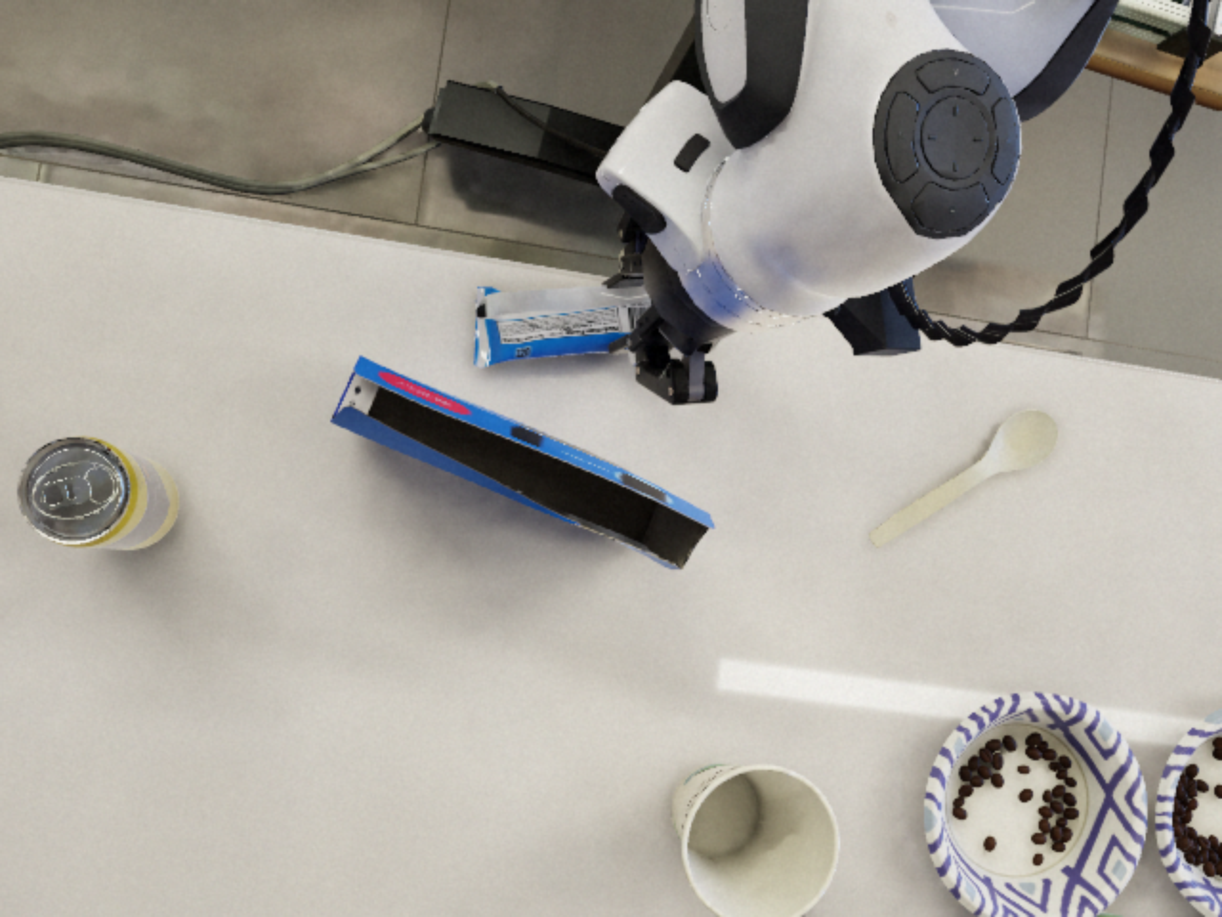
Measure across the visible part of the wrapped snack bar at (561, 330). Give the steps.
Real size ≈ 4.1 cm
Endpoints: (561, 288), (562, 355)
Apparent size = √((562 − 561)² + (355 − 288)²) = 67 px
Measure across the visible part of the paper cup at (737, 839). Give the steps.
Real size ≈ 9.0 cm
Endpoints: (679, 839), (839, 839)
Apparent size = 839 − 679 = 160 px
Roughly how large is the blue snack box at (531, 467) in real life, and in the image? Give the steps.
Real size ≈ 20.5 cm
Endpoints: (345, 388), (700, 540)
Apparent size = √((700 − 345)² + (540 − 388)²) = 386 px
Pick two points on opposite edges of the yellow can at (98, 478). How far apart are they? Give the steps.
Real size ≈ 5.5 cm
Endpoints: (96, 547), (100, 439)
Apparent size = √((100 − 96)² + (547 − 439)²) = 108 px
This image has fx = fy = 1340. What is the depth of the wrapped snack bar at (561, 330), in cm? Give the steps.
Distance from the camera = focal length × real size ÷ apparent size = 1340 × 4.1 ÷ 67 = 82.0 cm
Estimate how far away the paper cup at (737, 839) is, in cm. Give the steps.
Distance from the camera = focal length × real size ÷ apparent size = 1340 × 9.0 ÷ 160 = 75.4 cm
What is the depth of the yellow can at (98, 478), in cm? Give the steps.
Distance from the camera = focal length × real size ÷ apparent size = 1340 × 5.5 ÷ 108 = 68.2 cm
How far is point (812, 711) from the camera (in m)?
0.860
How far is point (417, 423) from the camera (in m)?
0.834
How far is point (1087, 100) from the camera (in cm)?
186.9
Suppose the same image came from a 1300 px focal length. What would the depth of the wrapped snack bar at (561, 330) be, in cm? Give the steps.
Distance from the camera = focal length × real size ÷ apparent size = 1300 × 4.1 ÷ 67 = 79.6 cm
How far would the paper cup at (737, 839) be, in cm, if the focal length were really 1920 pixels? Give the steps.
Distance from the camera = focal length × real size ÷ apparent size = 1920 × 9.0 ÷ 160 = 108.0 cm
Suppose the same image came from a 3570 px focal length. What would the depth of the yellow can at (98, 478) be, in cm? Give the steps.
Distance from the camera = focal length × real size ÷ apparent size = 3570 × 5.5 ÷ 108 = 181.8 cm
